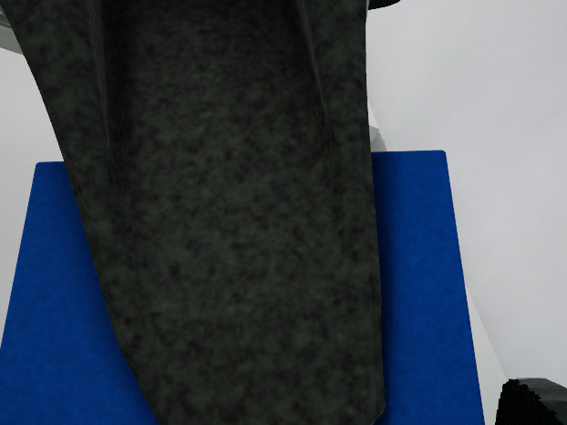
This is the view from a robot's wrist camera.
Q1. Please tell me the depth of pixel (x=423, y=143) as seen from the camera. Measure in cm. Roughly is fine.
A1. 75 centimeters.

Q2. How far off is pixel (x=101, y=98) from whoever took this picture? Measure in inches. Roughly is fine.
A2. 3 inches.

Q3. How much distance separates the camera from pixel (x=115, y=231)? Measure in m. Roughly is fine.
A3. 0.07 meters.

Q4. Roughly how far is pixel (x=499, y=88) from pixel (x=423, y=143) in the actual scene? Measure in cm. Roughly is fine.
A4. 13 centimeters.

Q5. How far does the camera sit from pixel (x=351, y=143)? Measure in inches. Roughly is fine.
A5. 3 inches.

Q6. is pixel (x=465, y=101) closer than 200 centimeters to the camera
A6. Yes.

